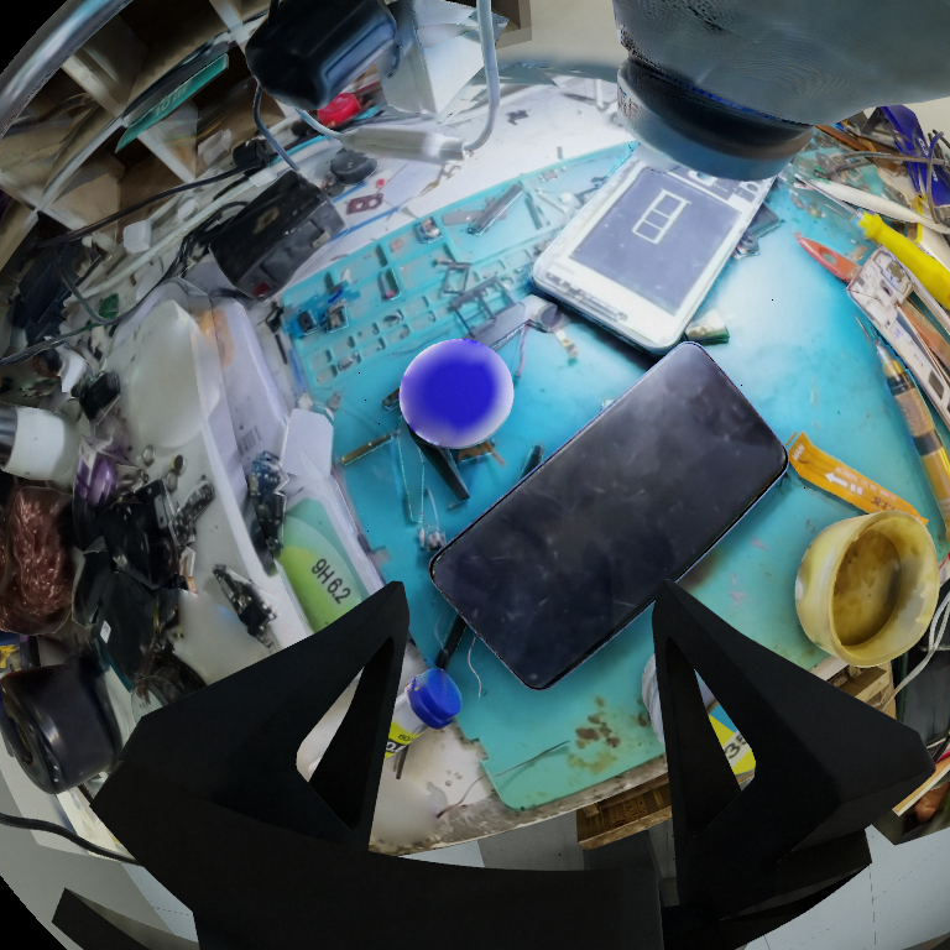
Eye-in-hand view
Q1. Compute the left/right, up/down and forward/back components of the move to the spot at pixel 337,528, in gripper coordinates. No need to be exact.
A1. Left: 9 centimetres, then down: 3 centimetres, then forward: 7 centimetres.

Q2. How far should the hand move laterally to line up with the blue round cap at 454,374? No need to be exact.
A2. Left: 4 centimetres.

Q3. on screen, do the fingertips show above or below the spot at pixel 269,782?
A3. Above.

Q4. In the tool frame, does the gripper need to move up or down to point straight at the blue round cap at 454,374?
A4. Up.

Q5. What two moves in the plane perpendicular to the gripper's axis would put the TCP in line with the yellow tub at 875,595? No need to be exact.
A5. Right: 17 centimetres, then down: 5 centimetres.

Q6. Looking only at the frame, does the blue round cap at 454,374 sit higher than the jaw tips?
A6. Yes.

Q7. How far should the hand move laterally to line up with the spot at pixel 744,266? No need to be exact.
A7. Right: 11 centimetres.

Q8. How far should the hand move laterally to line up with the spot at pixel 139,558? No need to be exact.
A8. Left: 18 centimetres.

